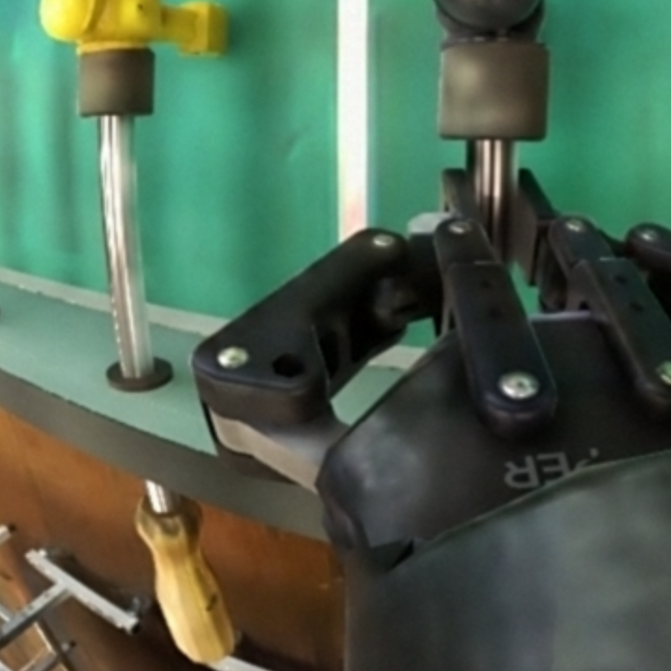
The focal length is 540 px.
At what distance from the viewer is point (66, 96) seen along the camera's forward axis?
0.999ft

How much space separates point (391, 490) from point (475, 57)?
0.361 ft

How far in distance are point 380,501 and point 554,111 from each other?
0.19 meters

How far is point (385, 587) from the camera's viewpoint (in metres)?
0.06

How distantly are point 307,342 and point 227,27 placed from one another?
213 millimetres

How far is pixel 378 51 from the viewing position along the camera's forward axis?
0.22m

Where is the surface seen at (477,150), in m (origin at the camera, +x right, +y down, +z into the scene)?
(0.040, -0.051, 0.142)

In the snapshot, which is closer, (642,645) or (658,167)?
(642,645)

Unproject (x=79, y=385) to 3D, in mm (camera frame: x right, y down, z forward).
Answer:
(-114, 28, 230)

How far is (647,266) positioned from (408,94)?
146 millimetres

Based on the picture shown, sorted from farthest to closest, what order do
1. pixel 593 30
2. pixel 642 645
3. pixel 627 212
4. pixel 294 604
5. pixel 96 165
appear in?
pixel 294 604 → pixel 96 165 → pixel 627 212 → pixel 593 30 → pixel 642 645

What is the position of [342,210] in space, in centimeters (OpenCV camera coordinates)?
(0.3, -5.9, 25.3)

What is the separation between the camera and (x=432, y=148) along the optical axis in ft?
0.74

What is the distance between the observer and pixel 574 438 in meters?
0.08

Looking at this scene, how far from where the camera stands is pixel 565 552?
0.04 meters

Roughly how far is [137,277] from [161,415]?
2.28 inches

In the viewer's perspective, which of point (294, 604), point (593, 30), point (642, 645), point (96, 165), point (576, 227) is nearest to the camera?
point (642, 645)

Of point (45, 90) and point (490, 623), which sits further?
point (45, 90)

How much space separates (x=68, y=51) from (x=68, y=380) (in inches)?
8.47

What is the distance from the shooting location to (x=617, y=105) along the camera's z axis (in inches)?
7.35

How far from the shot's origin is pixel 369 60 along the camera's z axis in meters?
0.22

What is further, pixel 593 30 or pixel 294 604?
pixel 294 604

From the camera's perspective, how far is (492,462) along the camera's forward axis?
0.244 feet
